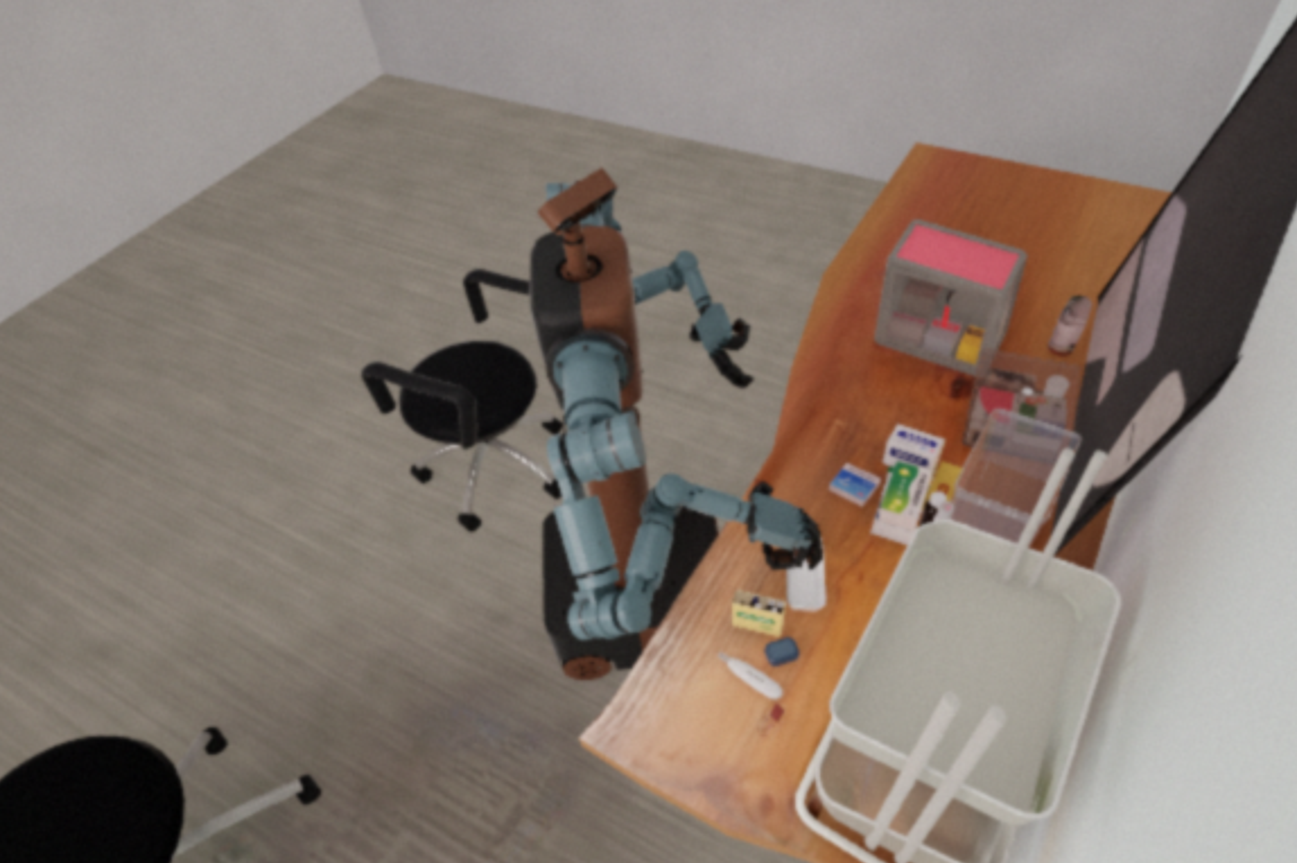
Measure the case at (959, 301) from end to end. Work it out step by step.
True span ≈ 34.4 cm
Endpoints: (883, 279), (1009, 316)
Span in the image = √((1009 − 883)² + (316 − 279)²) = 131 px
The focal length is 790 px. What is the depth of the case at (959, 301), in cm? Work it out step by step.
Depth = focal length × true span / span in the image = 790 × 34.4 / 131 = 207.5 cm
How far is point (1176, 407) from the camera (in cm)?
134.1
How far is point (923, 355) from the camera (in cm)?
204.8
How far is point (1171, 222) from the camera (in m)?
1.80
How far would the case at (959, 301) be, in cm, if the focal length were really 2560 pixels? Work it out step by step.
Depth = focal length × true span / span in the image = 2560 × 34.4 / 131 = 672.2 cm
